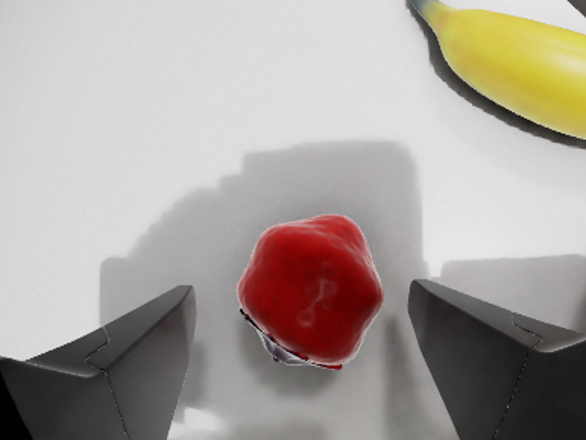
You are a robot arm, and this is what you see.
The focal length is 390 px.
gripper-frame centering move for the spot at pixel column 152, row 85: left 64 mm, up 63 mm
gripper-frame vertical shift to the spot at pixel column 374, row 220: up 14 mm
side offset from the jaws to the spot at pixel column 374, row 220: right 26 mm
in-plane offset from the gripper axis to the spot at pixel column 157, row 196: left 57 mm, up 16 mm
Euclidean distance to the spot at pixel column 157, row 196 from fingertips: 82 mm
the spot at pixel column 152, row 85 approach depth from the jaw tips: 81 mm
